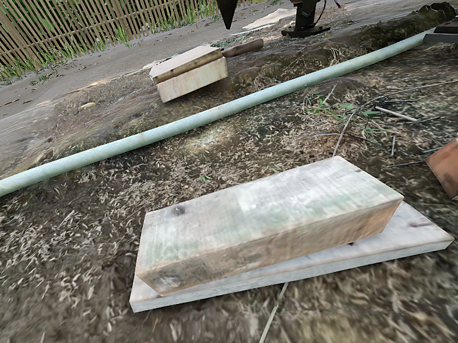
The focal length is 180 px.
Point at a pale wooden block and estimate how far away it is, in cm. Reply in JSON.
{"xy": [331, 220], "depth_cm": 12.2}
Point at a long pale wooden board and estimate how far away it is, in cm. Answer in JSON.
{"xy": [409, 223], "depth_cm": 14.8}
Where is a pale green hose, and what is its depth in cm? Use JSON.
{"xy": [273, 92], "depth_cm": 38.0}
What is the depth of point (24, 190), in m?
0.344
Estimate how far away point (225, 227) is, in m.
0.137
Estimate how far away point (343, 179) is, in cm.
14.1
